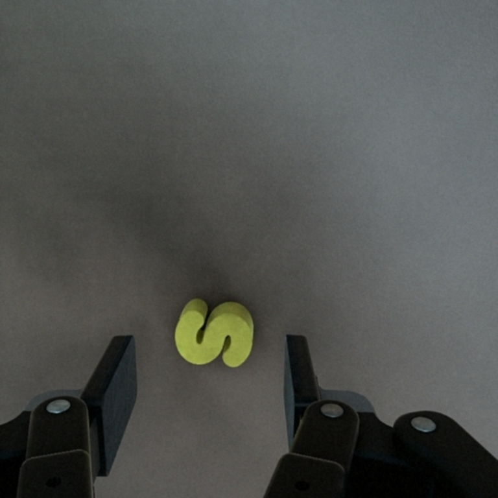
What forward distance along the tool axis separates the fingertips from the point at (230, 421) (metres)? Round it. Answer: 0.03 meters more.
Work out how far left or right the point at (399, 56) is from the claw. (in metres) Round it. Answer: 0.06 meters right, more or less.
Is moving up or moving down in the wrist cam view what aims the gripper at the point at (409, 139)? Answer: It has to go up to point at the point at (409, 139).
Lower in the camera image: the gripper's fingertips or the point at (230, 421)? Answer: The point at (230, 421) is lower in the camera image.
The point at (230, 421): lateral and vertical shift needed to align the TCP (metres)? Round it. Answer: Jog 0.00 meters right and 0.04 meters down.
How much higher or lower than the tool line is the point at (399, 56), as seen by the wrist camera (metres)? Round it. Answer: Move 0.09 meters up.
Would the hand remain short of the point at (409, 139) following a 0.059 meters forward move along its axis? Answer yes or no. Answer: no
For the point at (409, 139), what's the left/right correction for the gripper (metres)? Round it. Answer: Should be 0.06 meters right.
